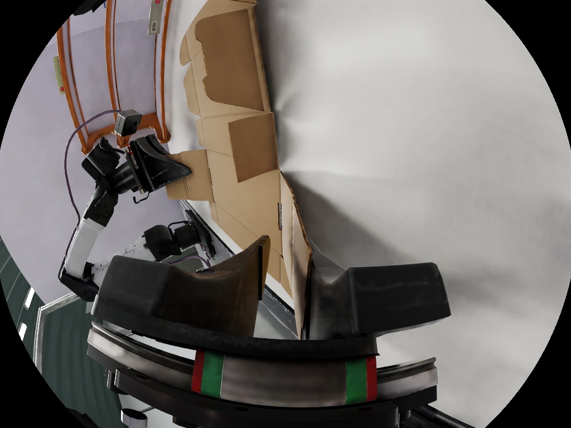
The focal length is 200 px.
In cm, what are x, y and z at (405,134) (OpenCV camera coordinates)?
(5.8, -3.9, 8.0)

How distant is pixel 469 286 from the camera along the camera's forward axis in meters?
0.07

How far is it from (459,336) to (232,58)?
0.24 meters

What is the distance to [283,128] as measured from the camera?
14.5 centimetres

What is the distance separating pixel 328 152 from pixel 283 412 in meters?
0.13

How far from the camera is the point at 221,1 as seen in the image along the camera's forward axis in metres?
0.10

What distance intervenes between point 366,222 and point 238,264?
0.264 feet

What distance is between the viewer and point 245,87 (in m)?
0.12

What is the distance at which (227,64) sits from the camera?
0.335 ft

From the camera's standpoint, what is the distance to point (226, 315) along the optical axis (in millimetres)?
66

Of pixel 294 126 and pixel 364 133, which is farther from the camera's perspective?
pixel 294 126

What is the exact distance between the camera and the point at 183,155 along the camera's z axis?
0.968ft

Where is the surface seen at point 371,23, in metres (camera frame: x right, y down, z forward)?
(0.044, -0.097, 0.063)

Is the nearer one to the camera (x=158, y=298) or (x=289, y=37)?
(x=158, y=298)

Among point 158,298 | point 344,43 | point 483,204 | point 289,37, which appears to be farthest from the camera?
point 289,37

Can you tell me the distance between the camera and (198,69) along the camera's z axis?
19.9 cm

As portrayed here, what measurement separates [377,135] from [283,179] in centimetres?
7.8
